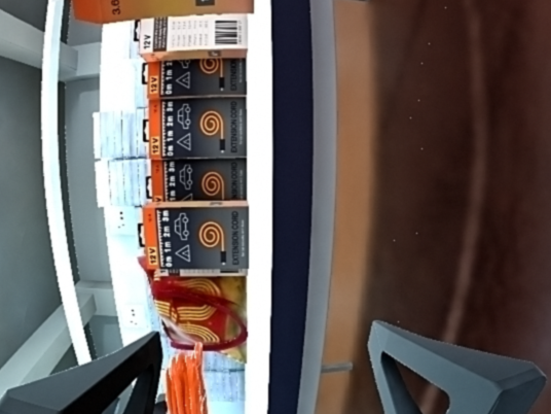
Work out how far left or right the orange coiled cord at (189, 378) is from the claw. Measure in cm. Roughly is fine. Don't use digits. Seven centimetres left.
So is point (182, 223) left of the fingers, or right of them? Left.
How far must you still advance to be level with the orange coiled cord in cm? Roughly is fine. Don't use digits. Sixteen centimetres.
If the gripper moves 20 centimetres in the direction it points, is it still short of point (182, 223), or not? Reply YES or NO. YES.
